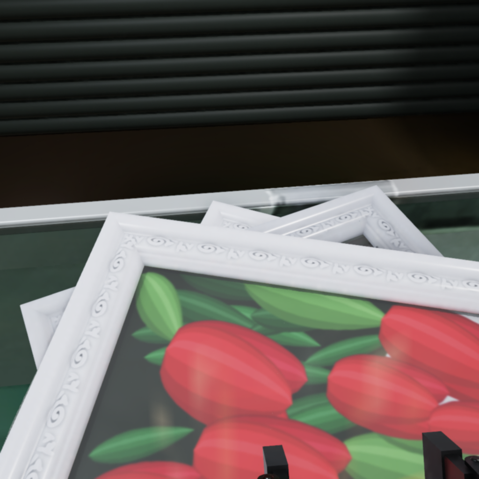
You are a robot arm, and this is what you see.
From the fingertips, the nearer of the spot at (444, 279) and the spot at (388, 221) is the spot at (444, 279).
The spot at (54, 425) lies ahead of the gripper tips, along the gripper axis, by seven centimetres.
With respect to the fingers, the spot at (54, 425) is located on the left.
